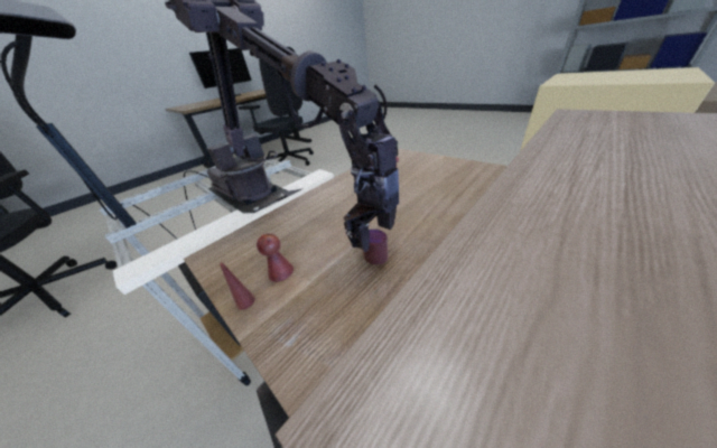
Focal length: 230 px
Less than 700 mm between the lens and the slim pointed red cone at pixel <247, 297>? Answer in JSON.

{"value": true}

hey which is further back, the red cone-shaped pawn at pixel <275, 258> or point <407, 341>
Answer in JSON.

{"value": "red cone-shaped pawn at pixel <275, 258>"}

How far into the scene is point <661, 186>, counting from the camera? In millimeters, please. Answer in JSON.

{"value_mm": 211}

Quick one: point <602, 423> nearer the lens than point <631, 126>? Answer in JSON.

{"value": true}

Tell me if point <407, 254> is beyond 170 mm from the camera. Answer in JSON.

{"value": true}

